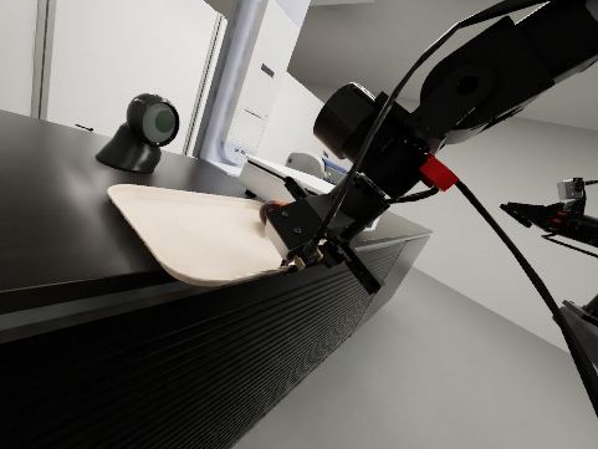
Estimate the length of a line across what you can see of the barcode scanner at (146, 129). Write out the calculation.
True size ~ 16.2 cm
Edge pixels: (119, 170), (166, 99)
Apparent size = sqrt((166 - 119)**2 + (170 - 99)**2) = 85 px
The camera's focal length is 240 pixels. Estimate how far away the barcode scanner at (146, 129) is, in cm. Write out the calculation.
Distance from the camera = focal length * true size / apparent size = 240 * 16.2 / 85 = 45.7 cm
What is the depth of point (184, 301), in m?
0.283
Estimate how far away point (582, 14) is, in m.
0.154
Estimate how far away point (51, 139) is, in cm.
47.3
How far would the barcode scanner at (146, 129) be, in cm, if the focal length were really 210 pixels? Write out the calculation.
Distance from the camera = focal length * true size / apparent size = 210 * 16.2 / 85 = 40.0 cm
